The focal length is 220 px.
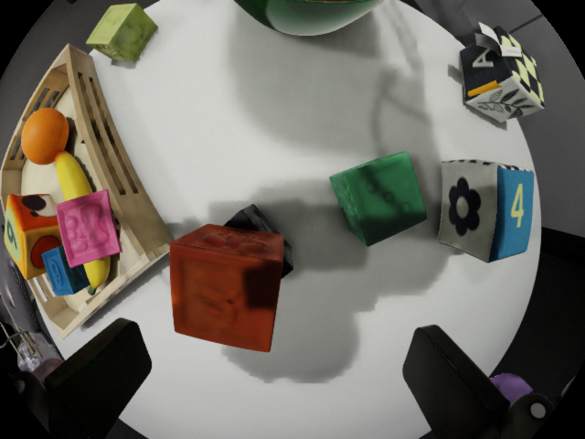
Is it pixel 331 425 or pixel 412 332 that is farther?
pixel 331 425

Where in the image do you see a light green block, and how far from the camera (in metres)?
[131, 33], 0.130 metres

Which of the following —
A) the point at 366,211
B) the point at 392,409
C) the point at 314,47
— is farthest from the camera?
the point at 392,409

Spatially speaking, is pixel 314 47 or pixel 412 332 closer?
pixel 314 47

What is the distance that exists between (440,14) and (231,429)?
183.2 centimetres

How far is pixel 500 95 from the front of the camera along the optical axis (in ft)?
0.430

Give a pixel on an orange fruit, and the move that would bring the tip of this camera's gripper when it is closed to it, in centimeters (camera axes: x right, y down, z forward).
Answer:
(58, 133), offset (-26.3, -13.7, 7.2)

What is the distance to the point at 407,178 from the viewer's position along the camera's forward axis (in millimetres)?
143

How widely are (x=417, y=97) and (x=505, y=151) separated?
15.9 centimetres

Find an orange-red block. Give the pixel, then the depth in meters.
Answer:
[219,284], 0.098 meters

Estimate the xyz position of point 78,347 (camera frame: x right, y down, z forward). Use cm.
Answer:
(-40.4, 24.0, 22.9)

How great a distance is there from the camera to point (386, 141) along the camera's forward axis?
19.0cm

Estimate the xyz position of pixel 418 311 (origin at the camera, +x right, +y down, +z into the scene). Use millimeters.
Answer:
(149, 109, 221)

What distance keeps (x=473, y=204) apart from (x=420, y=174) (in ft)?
0.219

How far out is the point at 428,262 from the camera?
211 mm

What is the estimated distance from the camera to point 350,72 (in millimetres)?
178

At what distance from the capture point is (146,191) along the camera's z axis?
19.2cm

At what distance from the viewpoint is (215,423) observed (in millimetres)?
253

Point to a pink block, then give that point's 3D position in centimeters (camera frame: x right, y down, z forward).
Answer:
[94,228], at (-16.0, 0.7, 13.0)

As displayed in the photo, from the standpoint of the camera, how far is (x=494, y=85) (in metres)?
0.125

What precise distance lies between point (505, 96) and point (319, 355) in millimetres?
354
